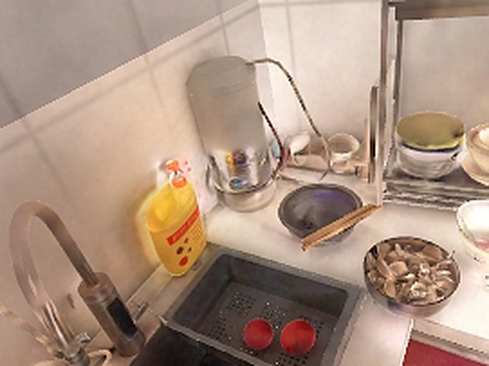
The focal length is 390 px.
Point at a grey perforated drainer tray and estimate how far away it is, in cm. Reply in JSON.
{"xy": [284, 291], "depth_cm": 95.2}
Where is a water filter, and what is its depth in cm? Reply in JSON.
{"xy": [235, 175], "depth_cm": 105.6}
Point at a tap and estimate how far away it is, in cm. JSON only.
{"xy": [114, 321], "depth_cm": 73.2}
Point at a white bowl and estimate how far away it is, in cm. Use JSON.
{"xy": [477, 222], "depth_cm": 71.0}
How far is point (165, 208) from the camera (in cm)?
86.1
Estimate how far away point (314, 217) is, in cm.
104.6
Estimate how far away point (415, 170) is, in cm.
101.7
